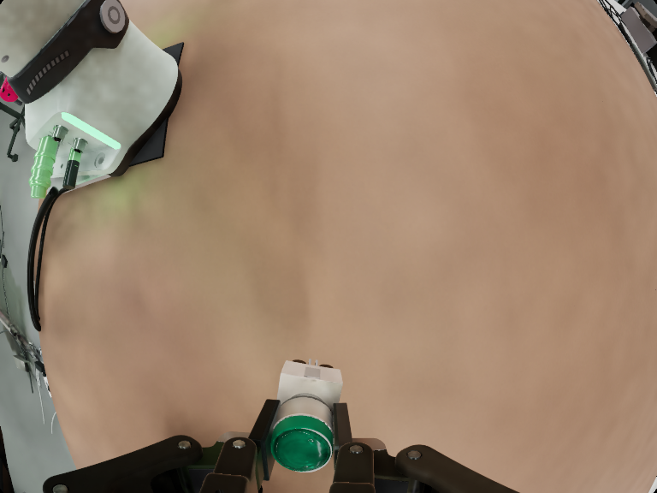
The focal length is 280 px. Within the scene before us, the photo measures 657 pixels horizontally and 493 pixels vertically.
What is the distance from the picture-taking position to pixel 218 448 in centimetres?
7.8

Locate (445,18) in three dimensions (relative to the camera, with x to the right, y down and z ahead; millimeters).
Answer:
(149, -290, 253)

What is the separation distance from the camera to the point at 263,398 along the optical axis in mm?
212

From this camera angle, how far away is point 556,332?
0.693ft

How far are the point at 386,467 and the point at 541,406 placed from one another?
0.26 metres

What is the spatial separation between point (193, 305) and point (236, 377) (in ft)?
0.24

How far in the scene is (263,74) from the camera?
0.799 ft

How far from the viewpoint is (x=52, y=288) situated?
22.4cm

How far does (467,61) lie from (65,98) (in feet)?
1.31

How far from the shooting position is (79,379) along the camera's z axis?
0.697ft

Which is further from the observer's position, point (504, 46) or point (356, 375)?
point (504, 46)

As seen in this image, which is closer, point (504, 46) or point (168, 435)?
point (168, 435)

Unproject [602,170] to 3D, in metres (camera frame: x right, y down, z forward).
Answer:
(0.352, -0.097, 0.228)

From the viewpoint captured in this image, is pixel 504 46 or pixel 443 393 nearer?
pixel 443 393

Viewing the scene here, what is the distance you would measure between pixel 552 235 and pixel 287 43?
0.34 meters

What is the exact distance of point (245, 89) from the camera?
9.52 inches

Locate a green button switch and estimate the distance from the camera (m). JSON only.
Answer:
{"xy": [306, 426], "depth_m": 0.091}

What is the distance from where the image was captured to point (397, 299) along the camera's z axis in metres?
0.22
